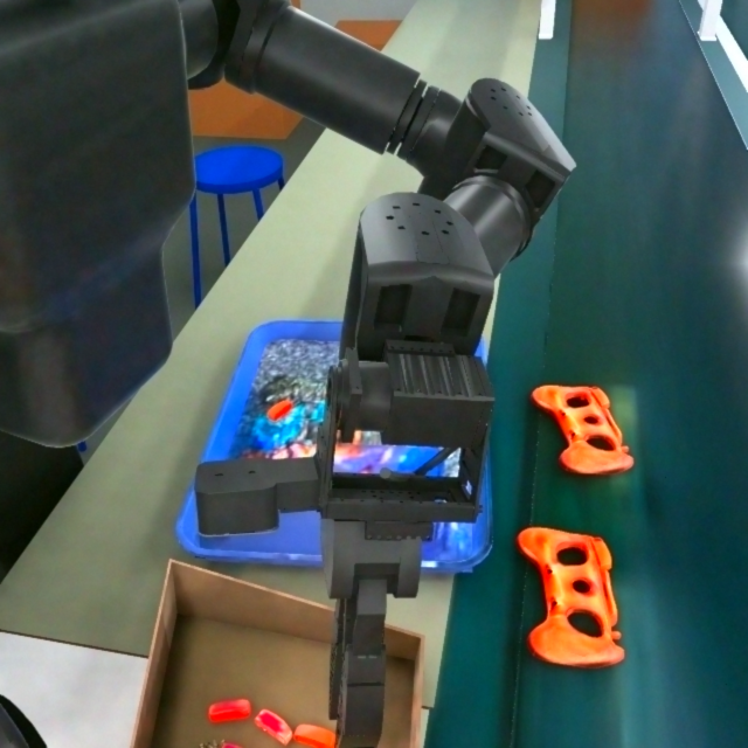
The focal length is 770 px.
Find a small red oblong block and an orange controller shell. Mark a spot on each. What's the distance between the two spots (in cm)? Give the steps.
Small red oblong block: pixel (220, 707), depth ~ 63.0 cm
Orange controller shell: pixel (559, 644), depth ~ 65.2 cm
Offset across the image ~ 28.6 cm
Depth offset = 65.2 - 63.0 = 2.2 cm
Straight-line distance = sqrt(offset across the image**2 + depth offset**2) = sqrt(28.6**2 + 2.2**2) = 28.7 cm
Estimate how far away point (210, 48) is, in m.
0.674
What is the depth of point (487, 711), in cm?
63.5
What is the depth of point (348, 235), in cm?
131.5
